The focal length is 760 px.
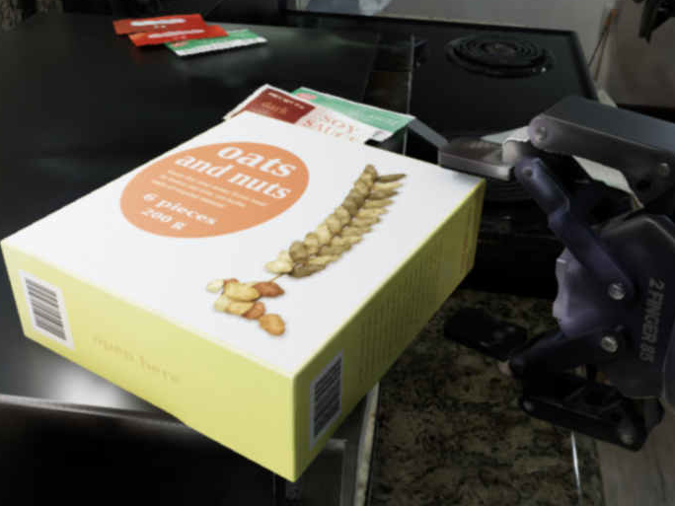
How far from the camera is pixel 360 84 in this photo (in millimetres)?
550

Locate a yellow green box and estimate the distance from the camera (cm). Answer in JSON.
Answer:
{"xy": [286, 224], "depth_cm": 29.7}

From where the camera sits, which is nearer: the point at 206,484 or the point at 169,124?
the point at 206,484

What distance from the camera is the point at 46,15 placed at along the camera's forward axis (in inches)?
26.35

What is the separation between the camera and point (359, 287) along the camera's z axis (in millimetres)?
264

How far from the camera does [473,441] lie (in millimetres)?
652

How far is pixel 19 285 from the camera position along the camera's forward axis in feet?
0.947

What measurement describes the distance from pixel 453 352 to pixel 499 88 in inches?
22.66

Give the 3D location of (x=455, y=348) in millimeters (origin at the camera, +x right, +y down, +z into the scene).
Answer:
(117, 95, 752)

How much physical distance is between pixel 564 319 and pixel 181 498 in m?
0.173

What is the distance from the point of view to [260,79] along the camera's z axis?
55.3 centimetres

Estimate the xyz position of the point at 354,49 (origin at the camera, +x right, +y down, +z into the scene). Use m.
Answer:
(0.014, -0.165, 0.614)

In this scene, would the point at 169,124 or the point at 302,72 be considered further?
the point at 302,72

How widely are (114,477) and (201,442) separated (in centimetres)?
4.5

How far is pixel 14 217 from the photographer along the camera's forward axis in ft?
1.253

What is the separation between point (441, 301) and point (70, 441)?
0.162 m

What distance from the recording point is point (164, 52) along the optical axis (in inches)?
23.44

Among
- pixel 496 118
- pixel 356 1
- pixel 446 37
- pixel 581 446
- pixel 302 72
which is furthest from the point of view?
pixel 356 1
